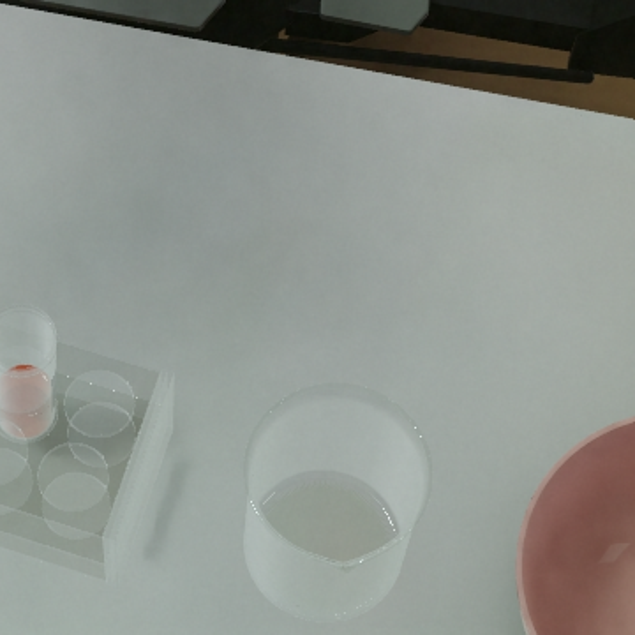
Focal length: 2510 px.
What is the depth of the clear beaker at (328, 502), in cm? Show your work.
Physical span ≈ 7.5 cm
Edges: (246, 502), (428, 502)
Span in pixels = 428 − 246 = 182 px
Distance from the camera = focal length × physical span ÷ span in pixels = 2510 × 7.5 ÷ 182 = 103.4 cm
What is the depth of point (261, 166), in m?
1.217
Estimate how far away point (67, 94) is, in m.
1.236
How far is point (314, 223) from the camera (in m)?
1.204
